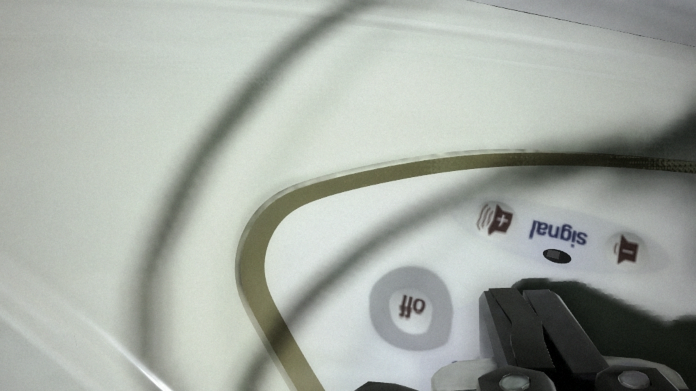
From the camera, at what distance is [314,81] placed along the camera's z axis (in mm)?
200

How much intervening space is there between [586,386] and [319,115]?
0.093 m

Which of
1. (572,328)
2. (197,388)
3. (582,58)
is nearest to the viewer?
(572,328)

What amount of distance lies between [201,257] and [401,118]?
56 millimetres

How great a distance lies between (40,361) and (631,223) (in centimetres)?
13.9

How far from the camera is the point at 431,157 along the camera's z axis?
0.630 ft

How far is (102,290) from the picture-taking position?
18.3 cm

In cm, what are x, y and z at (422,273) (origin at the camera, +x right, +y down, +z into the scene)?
(1.6, 1.7, 18.3)

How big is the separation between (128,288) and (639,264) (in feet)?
0.368

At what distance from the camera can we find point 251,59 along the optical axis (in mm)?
202

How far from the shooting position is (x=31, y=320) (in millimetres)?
186

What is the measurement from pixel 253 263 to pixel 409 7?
7.5 centimetres

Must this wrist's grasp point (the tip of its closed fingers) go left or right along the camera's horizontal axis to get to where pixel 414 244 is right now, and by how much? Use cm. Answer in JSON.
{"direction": "left", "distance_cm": 2.0}

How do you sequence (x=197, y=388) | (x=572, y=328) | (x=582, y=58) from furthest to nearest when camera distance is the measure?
(x=582, y=58), (x=197, y=388), (x=572, y=328)

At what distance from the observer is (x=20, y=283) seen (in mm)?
185

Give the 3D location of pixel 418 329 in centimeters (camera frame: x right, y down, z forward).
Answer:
(1.5, 2.9, 17.9)

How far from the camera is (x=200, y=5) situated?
0.208 metres

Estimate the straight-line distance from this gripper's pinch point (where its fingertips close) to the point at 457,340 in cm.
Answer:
1.4

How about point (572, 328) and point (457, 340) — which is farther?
point (457, 340)

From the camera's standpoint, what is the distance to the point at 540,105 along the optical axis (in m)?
0.196

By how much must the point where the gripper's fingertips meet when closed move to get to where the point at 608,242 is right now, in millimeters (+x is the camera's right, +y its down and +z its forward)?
(23, -18, 15)

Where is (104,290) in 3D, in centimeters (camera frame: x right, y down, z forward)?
(-5.4, 2.1, 18.3)

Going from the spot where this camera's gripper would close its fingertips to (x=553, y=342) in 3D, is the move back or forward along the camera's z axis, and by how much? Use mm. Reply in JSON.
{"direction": "back", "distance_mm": 27}

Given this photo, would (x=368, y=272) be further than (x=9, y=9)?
No

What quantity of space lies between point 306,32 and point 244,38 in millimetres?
15

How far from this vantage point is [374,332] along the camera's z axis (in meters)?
0.179

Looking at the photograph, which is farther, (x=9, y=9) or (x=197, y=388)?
(x=9, y=9)
